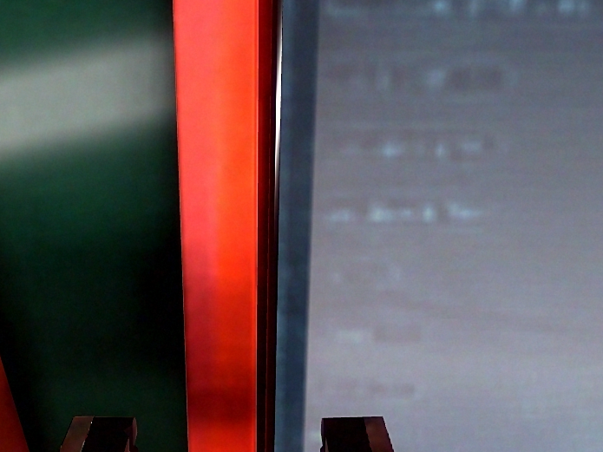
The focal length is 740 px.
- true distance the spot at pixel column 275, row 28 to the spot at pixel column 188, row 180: 1.7 in.
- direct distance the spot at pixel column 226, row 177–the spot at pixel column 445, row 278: 2.6 in.
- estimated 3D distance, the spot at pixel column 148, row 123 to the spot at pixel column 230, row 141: 1.3 in.
